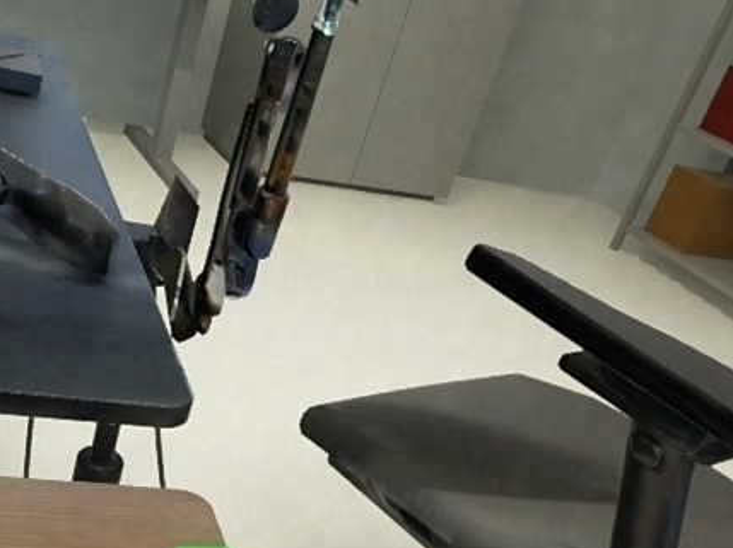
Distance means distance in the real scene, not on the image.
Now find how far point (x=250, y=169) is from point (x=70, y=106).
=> Just about 0.526 metres.
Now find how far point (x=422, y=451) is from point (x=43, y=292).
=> Just about 0.525 metres.
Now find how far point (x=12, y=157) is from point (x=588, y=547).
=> Just about 0.663 metres.
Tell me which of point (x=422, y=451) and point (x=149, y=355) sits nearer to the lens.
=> Point (x=149, y=355) sits closer.
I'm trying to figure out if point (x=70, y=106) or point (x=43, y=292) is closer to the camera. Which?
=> It's point (x=43, y=292).
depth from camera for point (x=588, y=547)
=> Its depth is about 1.007 metres.
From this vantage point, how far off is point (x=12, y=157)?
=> Maybe 0.713 metres.
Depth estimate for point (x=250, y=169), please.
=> 0.708 metres or so.
